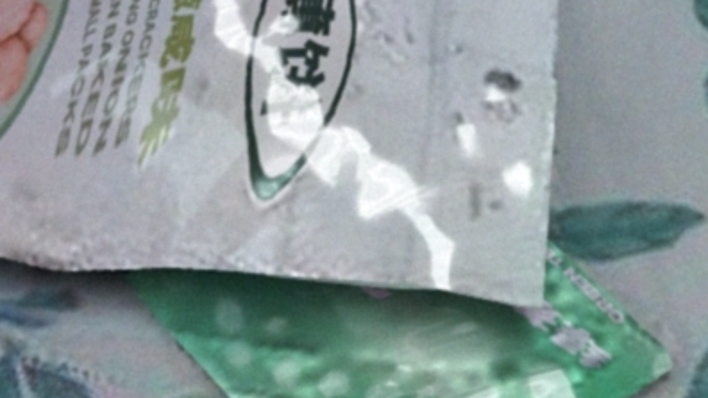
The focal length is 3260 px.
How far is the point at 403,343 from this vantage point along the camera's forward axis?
823 mm

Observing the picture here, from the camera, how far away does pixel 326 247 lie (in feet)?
2.659

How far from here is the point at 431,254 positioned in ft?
2.646

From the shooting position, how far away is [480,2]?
841mm

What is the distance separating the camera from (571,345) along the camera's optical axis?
821 mm

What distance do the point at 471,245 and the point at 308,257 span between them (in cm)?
4.1

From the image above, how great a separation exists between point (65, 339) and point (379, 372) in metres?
0.082

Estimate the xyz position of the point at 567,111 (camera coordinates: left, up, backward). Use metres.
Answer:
(-0.057, 0.023, -0.869)

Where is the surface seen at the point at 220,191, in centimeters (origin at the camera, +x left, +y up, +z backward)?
(3.3, 0.2, -81.6)

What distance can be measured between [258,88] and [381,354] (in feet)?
0.242

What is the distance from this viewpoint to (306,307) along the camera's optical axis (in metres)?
0.832

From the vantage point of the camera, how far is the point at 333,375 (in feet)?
2.690

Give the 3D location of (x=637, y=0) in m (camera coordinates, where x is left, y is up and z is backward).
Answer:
(-0.077, 0.054, -0.890)

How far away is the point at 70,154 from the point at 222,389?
0.233 feet

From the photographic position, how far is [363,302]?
83.1 cm

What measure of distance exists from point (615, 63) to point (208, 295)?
131 mm

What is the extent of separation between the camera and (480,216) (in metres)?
0.813
